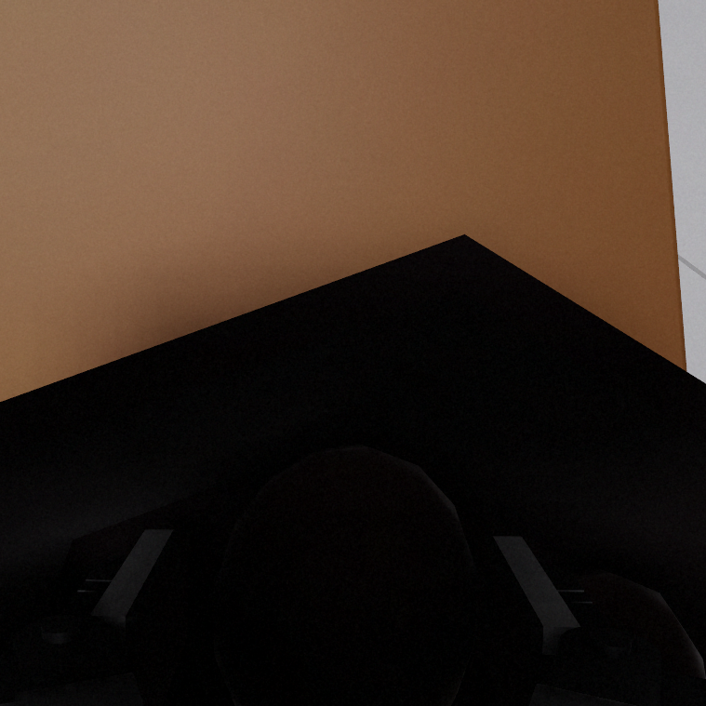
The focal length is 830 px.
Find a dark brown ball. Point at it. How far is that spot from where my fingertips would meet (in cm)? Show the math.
Where the fingertips would meet: at (330, 591), depth ≈ 14.8 cm
Dark brown ball: at (307, 602), depth ≈ 12.9 cm
Ahead = object depth − fingertip depth = 12.9 − 14.8 = -1.9 cm
Right of the fingertips ≈ -0.4 cm
Down from the fingertips ≈ -0.4 cm
Total distance = √(ahead² + right² + down²) = √((-1.9)² + (-0.4)² + (-0.4)²) = 2.0 cm
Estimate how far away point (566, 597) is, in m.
0.130
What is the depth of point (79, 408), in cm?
9.7
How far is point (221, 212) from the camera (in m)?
0.162
